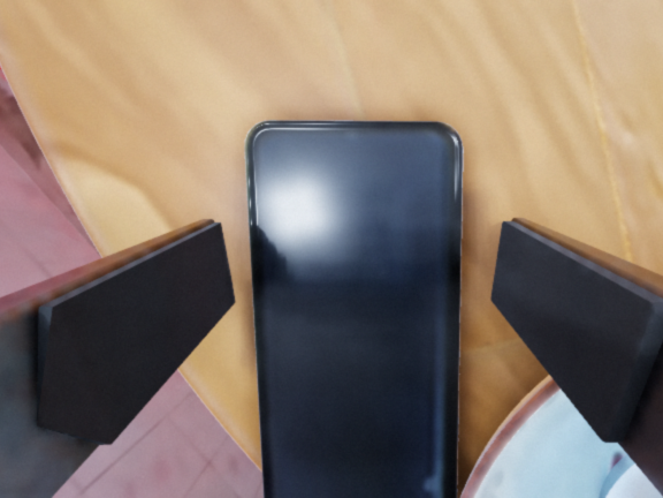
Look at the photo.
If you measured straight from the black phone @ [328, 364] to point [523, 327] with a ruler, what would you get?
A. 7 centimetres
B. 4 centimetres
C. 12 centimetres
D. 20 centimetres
A. 7 centimetres
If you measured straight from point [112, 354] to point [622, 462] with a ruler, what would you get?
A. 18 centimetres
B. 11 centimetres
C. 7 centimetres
A. 18 centimetres
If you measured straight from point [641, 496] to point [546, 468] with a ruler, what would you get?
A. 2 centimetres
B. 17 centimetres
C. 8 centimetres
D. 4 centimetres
D. 4 centimetres
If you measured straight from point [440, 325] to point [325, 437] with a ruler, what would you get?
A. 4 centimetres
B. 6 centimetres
B. 6 centimetres
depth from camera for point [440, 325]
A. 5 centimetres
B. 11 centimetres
B. 11 centimetres
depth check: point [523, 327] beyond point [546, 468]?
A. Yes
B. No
B. No
